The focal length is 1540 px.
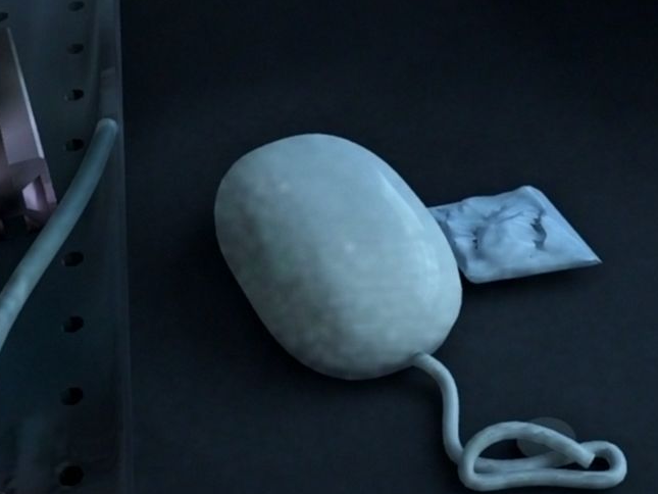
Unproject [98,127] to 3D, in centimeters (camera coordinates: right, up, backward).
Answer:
(-6.8, 3.5, -45.5)

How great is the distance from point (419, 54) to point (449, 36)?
0.01m

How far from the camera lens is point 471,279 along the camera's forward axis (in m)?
0.41

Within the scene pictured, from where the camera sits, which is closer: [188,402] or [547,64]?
[188,402]

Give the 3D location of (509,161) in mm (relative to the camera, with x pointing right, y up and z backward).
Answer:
(53, 25, -450)

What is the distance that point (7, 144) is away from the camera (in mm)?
416

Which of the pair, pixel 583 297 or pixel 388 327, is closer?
pixel 388 327

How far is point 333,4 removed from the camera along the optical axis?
1.707 feet

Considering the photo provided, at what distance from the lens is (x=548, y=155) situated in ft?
1.48

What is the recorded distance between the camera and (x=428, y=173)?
0.45 meters

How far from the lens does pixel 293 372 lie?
0.40 metres

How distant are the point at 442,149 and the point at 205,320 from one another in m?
0.09

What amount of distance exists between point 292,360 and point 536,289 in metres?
0.07

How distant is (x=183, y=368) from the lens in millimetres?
400

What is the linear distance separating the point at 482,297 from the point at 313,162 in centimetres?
5.7

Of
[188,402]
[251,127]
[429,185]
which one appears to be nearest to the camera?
[188,402]

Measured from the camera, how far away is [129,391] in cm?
39.1
